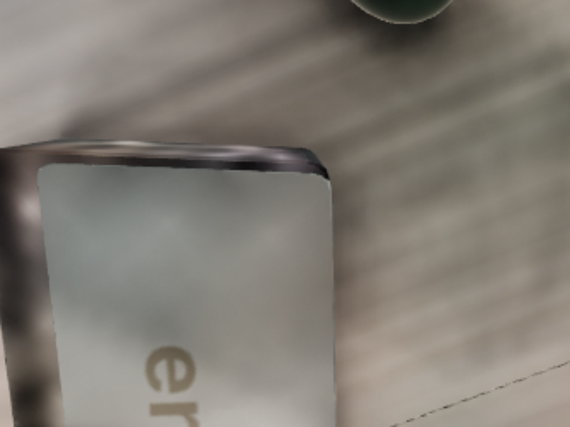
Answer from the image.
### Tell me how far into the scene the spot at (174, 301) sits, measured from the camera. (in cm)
Maybe 9.7cm.

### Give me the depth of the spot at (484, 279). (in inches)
5.1in or so.

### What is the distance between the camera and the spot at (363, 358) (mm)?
133mm.

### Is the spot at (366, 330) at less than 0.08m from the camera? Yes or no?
no

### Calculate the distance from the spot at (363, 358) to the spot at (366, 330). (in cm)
Somewhere around 0.7cm.

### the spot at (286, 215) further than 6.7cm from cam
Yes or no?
yes

